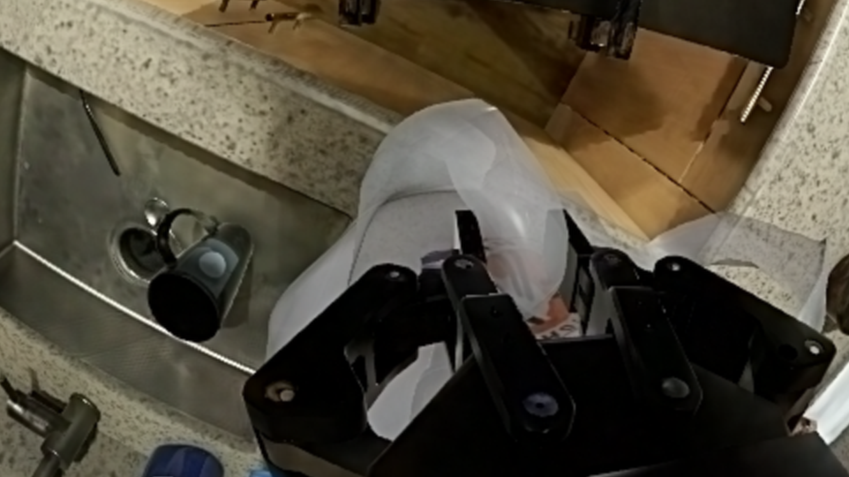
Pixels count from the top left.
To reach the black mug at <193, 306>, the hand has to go left.
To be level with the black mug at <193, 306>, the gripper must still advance 25.6 cm.
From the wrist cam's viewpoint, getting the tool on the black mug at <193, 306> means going down.
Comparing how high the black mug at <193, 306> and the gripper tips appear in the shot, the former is lower.
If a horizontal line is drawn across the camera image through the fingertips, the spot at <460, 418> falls below it.
